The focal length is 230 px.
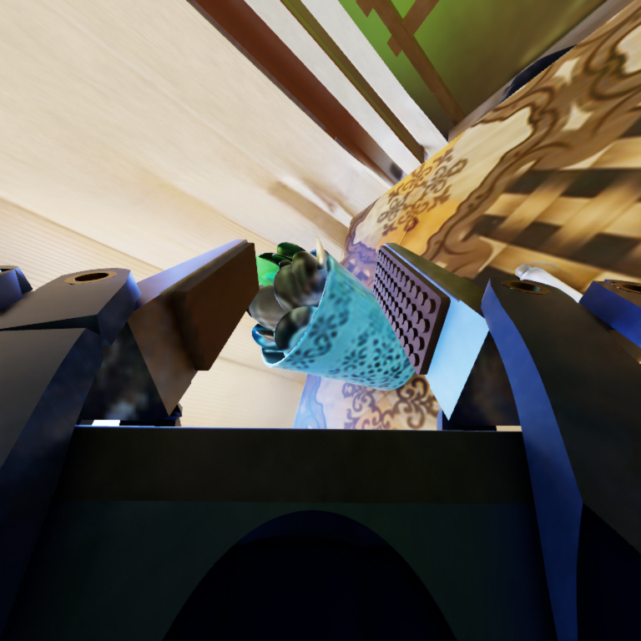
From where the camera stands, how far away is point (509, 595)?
0.011m

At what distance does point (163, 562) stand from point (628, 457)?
0.083 feet

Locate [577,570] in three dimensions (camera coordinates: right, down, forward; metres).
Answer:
(0.013, 0.012, 0.011)

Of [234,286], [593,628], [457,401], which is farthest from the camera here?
[234,286]

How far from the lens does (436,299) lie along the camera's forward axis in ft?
0.154

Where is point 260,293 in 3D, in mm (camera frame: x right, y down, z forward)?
(-45, -20, 172)

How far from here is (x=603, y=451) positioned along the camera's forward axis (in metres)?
0.013

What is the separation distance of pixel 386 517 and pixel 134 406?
47mm

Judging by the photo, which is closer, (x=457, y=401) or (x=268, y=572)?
(x=268, y=572)

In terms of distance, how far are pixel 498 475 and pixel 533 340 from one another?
0.014m

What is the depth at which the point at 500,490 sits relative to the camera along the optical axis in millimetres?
15

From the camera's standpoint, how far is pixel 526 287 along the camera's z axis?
38 mm

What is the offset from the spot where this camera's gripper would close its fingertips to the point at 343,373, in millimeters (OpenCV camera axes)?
(22, 69, 102)

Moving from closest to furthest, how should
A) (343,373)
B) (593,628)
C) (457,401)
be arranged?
1. (593,628)
2. (457,401)
3. (343,373)

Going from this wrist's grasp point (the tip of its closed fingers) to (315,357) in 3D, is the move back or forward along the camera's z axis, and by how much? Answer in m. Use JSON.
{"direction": "forward", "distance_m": 0.076}

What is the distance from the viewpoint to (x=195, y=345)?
0.050 meters

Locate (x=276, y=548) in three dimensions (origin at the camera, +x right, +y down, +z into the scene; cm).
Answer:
(-0.3, 1.6, 1.6)

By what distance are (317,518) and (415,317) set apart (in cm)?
4.8

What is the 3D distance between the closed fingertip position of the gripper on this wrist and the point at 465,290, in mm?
63

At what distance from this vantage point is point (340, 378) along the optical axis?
21.1 centimetres

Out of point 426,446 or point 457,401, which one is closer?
point 426,446

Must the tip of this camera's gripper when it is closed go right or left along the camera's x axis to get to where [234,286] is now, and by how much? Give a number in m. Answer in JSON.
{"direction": "left", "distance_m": 0.024}

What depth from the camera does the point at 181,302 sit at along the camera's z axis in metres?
0.045

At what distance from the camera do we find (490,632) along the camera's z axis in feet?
0.033

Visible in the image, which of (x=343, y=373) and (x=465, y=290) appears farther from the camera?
(x=343, y=373)
